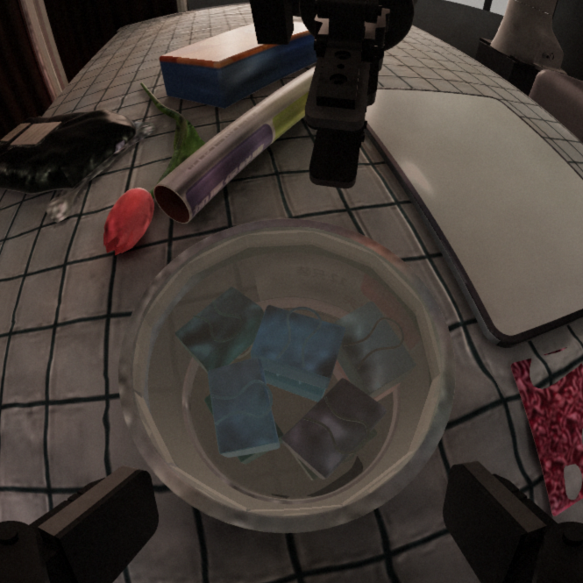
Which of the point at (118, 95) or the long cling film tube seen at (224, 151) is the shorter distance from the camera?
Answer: the long cling film tube seen at (224, 151)
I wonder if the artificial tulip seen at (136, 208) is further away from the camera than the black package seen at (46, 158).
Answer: no
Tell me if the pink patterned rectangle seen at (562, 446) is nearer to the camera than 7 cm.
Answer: no
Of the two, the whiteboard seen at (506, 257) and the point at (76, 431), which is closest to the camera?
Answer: the point at (76, 431)
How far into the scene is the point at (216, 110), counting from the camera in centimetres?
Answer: 29.4 cm
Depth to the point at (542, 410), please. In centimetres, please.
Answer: 13.3 cm
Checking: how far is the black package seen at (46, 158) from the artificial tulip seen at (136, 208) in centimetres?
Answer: 14.7 cm
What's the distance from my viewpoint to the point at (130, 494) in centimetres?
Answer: 6.7 cm
